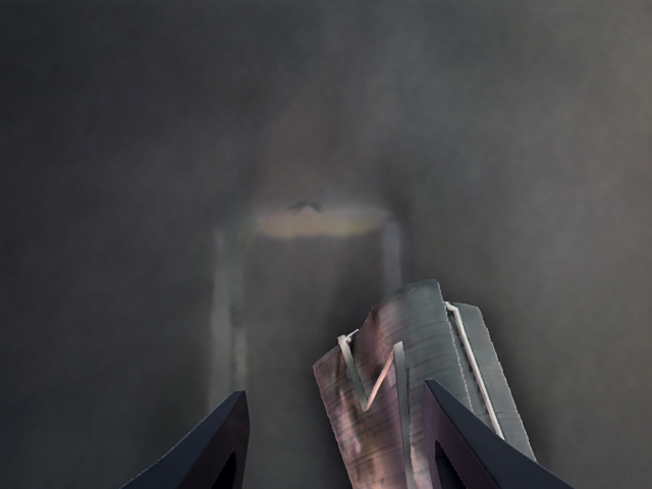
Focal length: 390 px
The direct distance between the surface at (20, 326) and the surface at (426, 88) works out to 228 mm.
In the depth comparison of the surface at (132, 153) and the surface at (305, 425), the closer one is the surface at (305, 425).
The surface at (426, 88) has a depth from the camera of 202 mm.
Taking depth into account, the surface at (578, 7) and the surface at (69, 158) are 278 mm apart.
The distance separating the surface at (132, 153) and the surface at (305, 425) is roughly 156 mm.
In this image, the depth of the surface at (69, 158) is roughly 200 mm.
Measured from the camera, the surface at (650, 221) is 183 mm away.
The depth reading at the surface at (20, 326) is 182 mm.
